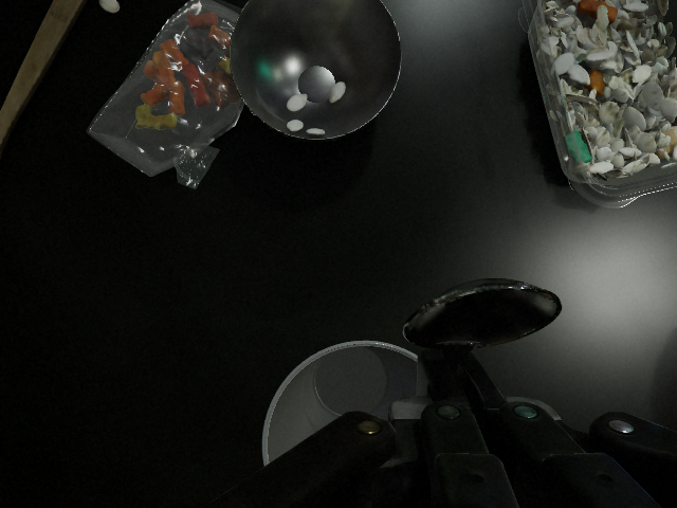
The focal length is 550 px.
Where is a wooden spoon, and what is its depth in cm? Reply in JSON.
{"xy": [44, 37], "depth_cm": 43.2}
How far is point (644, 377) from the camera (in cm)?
44.1
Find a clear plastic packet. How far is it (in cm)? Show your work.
Position in the image: (182, 87)
Endpoints: (136, 167), (239, 7)
Size in the image = sqrt((239 - 136)**2 + (167 - 7)**2) = 190 px
Real size ~ 15.4 cm
Distance from the camera = focal length * real size / size in the image = 550 * 15.4 / 190 = 44.6 cm
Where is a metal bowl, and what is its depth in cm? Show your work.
Position in the image: (266, 37)
Endpoints: (230, 71), (399, 71)
Size in the image = 399 - 230 = 169 px
Real size ~ 12.3 cm
Distance from the camera = focal length * real size / size in the image = 550 * 12.3 / 169 = 40.0 cm
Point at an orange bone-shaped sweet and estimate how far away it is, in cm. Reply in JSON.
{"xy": [584, 5], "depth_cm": 41.9}
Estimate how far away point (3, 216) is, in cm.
43.4
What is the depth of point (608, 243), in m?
0.45
